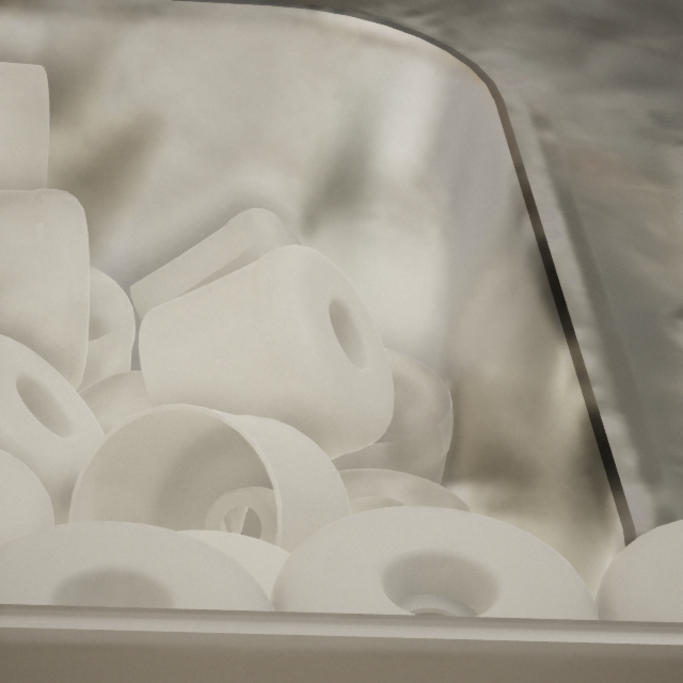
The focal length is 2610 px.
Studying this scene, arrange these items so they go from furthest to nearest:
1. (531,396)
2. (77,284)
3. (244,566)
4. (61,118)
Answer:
(61,118)
(77,284)
(531,396)
(244,566)

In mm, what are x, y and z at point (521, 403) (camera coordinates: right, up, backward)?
(45, -16, -656)

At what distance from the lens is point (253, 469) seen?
0.67 metres

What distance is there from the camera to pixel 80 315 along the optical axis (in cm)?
68.9

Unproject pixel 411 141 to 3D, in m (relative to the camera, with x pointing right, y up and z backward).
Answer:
(0.021, 0.059, -0.777)

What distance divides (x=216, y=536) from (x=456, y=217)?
202mm

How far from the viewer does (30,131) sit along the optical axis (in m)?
0.73

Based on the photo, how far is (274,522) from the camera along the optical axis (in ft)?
2.15

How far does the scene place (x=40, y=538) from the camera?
448 mm

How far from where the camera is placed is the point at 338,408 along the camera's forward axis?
669 mm

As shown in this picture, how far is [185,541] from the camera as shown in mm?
451

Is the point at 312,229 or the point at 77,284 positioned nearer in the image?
the point at 77,284

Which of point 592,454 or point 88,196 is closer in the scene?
point 592,454

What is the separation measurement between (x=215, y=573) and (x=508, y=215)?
26.9cm

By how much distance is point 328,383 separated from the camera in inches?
26.23

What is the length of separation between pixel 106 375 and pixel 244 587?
1.055ft

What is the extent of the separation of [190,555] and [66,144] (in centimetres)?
36.1

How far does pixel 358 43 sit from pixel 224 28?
0.04 metres

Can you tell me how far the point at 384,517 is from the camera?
0.46 metres

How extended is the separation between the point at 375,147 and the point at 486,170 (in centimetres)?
6.6

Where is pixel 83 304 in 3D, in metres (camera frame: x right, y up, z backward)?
(-0.068, 0.010, -0.689)

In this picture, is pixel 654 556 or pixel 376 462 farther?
pixel 376 462

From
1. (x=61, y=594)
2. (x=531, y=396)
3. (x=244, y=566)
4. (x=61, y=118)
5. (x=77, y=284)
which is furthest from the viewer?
(x=61, y=118)
